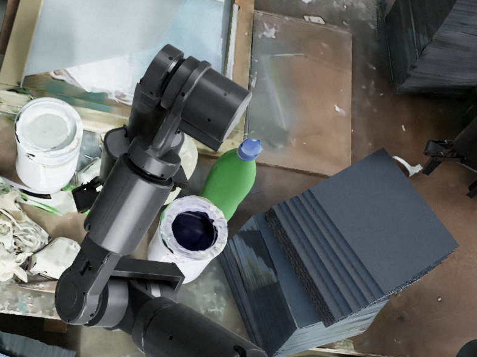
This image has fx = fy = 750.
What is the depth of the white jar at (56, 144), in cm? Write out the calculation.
Real size ≈ 10.3 cm
Opposite edges: (17, 144), (80, 144)
Apparent size = 80 - 17 = 63 px
Depth = focal length × real size / apparent size = 750 × 10.3 / 63 = 122.6 cm
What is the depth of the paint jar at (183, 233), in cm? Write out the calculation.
Real size ≈ 10.8 cm
Opposite edges: (160, 217), (216, 255)
Apparent size = √((216 - 160)² + (255 - 217)²) = 68 px
Depth = focal length × real size / apparent size = 750 × 10.8 / 68 = 119.1 cm
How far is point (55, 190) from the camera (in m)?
1.358
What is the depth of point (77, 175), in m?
1.377
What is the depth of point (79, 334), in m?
2.056
